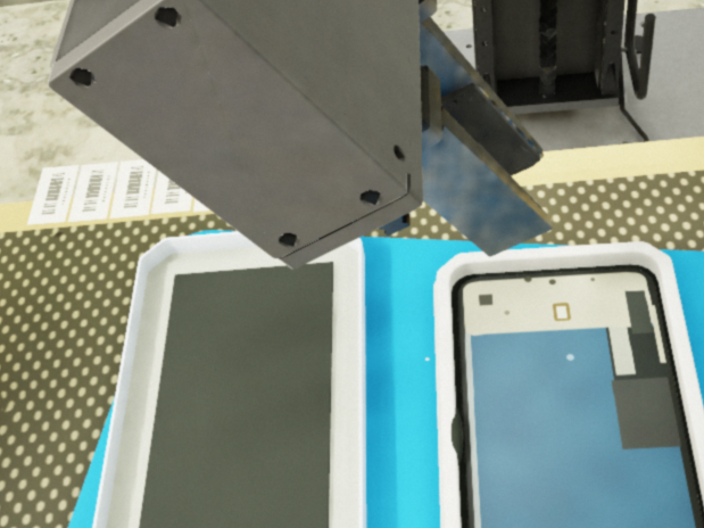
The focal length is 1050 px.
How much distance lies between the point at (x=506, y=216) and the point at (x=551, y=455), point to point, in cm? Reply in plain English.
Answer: Just about 8 centimeters.
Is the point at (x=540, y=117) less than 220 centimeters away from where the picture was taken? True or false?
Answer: True.
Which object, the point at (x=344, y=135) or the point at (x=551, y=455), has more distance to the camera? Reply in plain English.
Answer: The point at (x=551, y=455) lies farther out.
